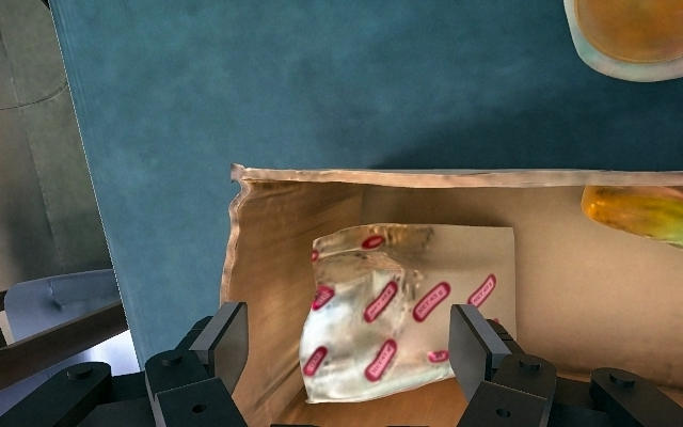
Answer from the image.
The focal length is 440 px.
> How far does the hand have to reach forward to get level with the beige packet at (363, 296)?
5.1 cm
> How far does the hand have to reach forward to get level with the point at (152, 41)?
23.3 cm
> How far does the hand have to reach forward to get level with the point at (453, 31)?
14.7 cm
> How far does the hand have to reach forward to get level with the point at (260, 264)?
4.5 cm
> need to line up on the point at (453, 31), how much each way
6.5 cm to the right and 13.0 cm up
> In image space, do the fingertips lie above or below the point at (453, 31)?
below
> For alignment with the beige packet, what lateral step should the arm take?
0.7 cm to the right
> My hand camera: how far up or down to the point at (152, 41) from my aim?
14.2 cm up
